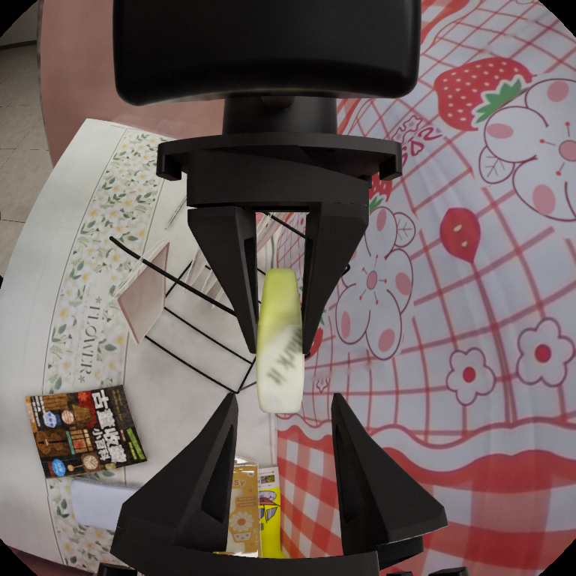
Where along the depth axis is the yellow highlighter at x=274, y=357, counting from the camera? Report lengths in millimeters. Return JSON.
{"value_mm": 133}
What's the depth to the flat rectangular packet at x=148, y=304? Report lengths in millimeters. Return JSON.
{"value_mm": 302}
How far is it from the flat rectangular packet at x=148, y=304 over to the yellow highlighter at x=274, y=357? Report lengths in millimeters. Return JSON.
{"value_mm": 240}
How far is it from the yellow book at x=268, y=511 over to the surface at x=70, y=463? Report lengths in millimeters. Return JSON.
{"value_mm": 360}
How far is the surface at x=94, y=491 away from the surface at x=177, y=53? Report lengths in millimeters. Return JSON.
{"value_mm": 509}
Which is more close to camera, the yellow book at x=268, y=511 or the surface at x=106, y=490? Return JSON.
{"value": "surface at x=106, y=490"}
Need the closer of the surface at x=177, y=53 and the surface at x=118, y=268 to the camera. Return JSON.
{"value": "surface at x=177, y=53"}
